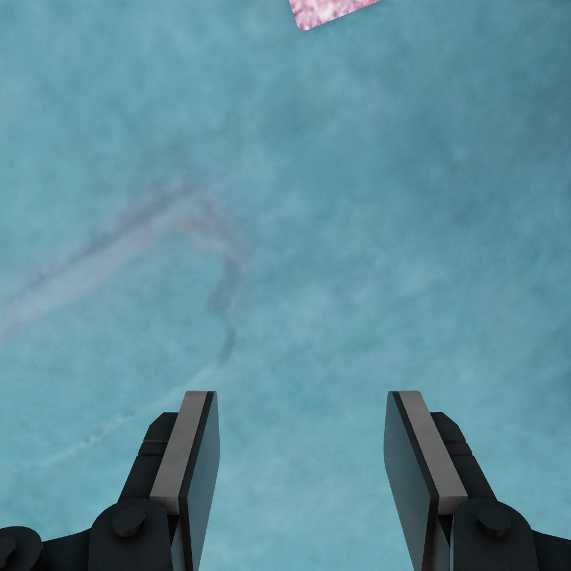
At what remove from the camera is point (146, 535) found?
0.084 m

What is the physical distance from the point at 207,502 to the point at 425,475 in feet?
0.156

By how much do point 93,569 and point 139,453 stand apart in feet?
0.108

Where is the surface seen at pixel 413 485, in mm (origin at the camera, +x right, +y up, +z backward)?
(25, -39, -105)

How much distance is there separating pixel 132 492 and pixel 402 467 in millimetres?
55

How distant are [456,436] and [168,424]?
63mm

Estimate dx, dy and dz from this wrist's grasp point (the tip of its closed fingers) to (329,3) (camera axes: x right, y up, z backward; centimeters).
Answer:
(1.4, 15.3, -9.5)

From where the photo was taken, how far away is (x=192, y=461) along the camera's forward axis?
0.102 m

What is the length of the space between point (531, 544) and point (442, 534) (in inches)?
0.57

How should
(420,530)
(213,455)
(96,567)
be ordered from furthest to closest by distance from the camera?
(213,455)
(420,530)
(96,567)

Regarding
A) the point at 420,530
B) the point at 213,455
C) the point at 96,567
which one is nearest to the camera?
the point at 96,567

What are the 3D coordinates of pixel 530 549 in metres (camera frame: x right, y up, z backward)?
(0.037, -0.040, -0.082)

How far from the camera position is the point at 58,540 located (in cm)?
8.9

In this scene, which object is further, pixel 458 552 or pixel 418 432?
pixel 418 432

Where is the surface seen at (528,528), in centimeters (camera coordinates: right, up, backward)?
(3.9, -3.9, -8.5)

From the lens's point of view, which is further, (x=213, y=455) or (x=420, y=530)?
(x=213, y=455)

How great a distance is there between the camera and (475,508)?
0.089 meters

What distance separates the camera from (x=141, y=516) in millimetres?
86

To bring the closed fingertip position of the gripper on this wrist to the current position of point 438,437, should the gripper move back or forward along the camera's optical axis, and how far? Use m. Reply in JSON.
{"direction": "back", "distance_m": 0.018}

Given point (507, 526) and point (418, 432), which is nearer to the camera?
point (507, 526)

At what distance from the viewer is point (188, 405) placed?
0.119 m

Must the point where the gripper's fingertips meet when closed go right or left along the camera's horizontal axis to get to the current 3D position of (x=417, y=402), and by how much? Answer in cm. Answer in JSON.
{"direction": "right", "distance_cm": 2.6}

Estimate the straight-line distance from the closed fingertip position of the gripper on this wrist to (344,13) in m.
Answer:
0.179

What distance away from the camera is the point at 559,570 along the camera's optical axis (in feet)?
0.276

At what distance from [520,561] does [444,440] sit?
3.5cm

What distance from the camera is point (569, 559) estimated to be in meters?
0.086

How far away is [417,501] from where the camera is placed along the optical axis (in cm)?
10.2
